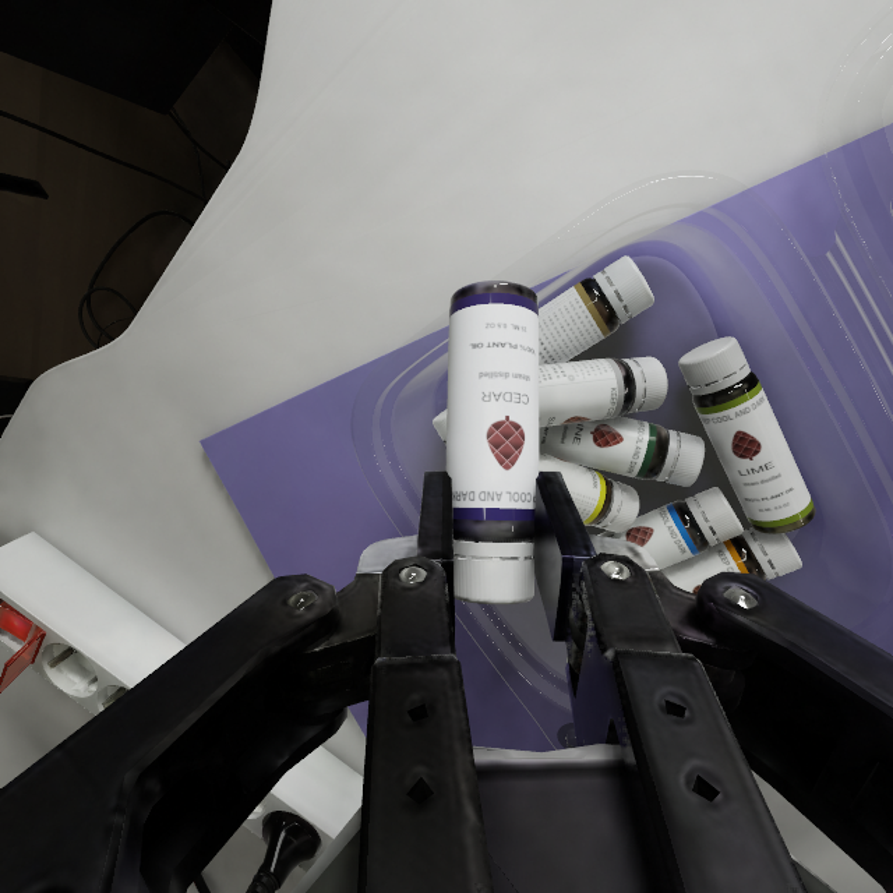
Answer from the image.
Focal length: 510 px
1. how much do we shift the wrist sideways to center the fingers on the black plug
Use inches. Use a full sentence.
The left/right gap between the gripper fingers and the black plug measures 3.8 inches to the left.
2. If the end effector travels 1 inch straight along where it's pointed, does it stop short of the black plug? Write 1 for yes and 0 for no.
1
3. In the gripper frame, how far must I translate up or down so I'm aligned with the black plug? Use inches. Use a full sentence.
In the tool frame, the up-or-down offset from the tool line to the black plug is 10.4 inches down.
